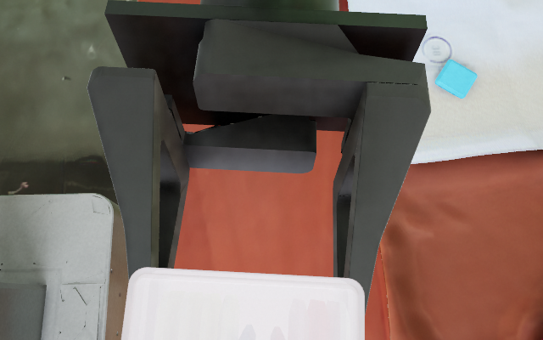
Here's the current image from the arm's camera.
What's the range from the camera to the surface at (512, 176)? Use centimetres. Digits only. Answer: 33.4
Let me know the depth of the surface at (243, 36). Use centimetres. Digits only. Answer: 13.9
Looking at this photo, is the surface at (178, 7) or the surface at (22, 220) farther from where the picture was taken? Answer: surface at (22, 220)
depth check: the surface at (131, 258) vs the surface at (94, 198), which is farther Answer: surface at (94, 198)
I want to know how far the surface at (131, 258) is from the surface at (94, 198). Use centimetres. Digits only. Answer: 89.5
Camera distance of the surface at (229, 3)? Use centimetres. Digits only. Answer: 15.3
